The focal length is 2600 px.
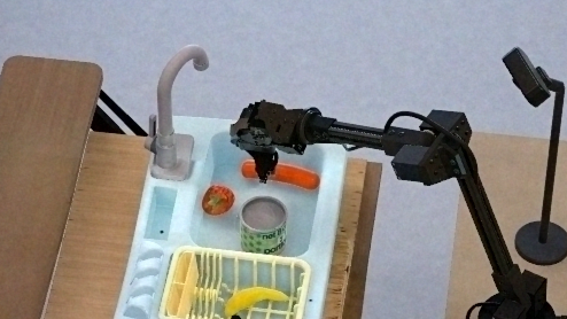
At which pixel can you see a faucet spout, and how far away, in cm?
[163, 146], 343.4 cm

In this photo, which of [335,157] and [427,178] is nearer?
[427,178]

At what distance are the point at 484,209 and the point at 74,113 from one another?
0.641m

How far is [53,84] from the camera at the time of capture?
356.3 centimetres

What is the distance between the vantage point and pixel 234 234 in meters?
3.472

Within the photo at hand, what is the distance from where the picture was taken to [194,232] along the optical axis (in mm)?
3441

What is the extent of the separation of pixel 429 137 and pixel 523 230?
40.2 centimetres

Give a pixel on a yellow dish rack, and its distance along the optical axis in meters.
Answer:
(186,259), 3.372 meters

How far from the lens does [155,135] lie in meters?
3.454

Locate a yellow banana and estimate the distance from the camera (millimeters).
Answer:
(250, 294), 3352 millimeters

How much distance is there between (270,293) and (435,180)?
33.0 cm

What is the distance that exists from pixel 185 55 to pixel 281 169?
9.67 inches

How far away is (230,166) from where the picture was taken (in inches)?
139.97

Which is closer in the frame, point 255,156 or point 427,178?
point 427,178

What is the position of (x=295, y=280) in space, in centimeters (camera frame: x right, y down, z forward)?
(1.6, 15.8, 338.2)

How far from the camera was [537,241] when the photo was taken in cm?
351.1

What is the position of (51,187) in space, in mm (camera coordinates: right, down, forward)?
(-307, 37, 3432)

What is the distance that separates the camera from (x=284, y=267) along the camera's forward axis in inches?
132.68

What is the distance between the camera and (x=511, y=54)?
3.268 m
